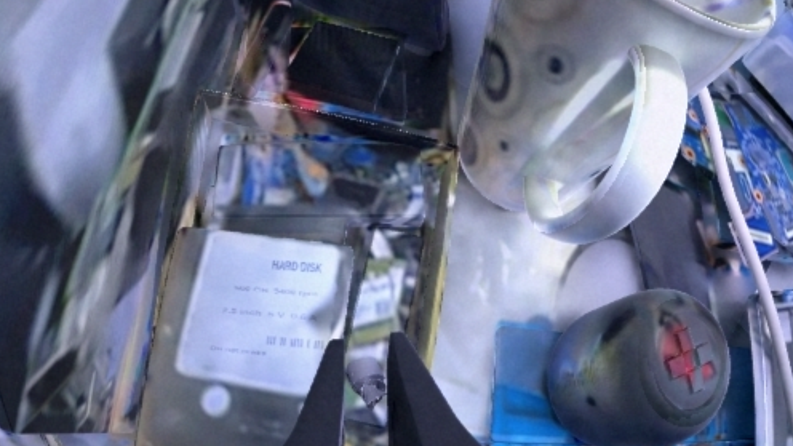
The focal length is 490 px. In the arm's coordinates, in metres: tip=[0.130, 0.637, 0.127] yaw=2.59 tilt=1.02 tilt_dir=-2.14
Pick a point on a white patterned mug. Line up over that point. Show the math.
White patterned mug: pixel (622, 48)
Going straight down, the gripper lands at: (351, 378)
Gap right in the picture ~ 0.069 m
Gap up in the picture ~ 0.073 m
Picture right, in the arm's axes = (cos(yaw), sin(yaw)) = (cos(2.59), sin(2.59)) = (-0.852, 0.524)
Picture up, in the arm's axes = (-sin(yaw), cos(yaw)) = (-0.524, -0.852)
Move = gap right * picture right + gap up * picture up = 0.069 * (-0.852, 0.524) + 0.073 * (-0.524, -0.852) = (-0.097, -0.026) m
New position = tip + move = (0.130, 0.637) + (-0.097, -0.026) = (0.033, 0.611) m
Length of the move = sqrt((-0.097)**2 + (-0.026)**2) = 0.100 m
Lined up already (within 0.02 m)? 0.100 >= 0.02, so no
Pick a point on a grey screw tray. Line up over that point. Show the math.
Grey screw tray: pixel (787, 77)
Going straight down, the gripper lands at: (351, 378)
Gap right in the picture ~ 0.263 m
Gap up in the picture ~ 0.150 m
Picture right, in the arm's axes = (cos(yaw), sin(yaw)) = (cos(2.59), sin(2.59)) = (-0.852, 0.524)
Picture up, in the arm's axes = (-sin(yaw), cos(yaw)) = (-0.524, -0.852)
Move = gap right * picture right + gap up * picture up = 0.263 * (-0.852, 0.524) + 0.150 * (-0.524, -0.852) = (-0.303, 0.010) m
New position = tip + move = (0.130, 0.637) + (-0.303, 0.010) = (-0.173, 0.647) m
Length of the move = sqrt((-0.303)**2 + 0.010**2) = 0.303 m
Lined up already (within 0.02 m)? 0.303 >= 0.02, so no
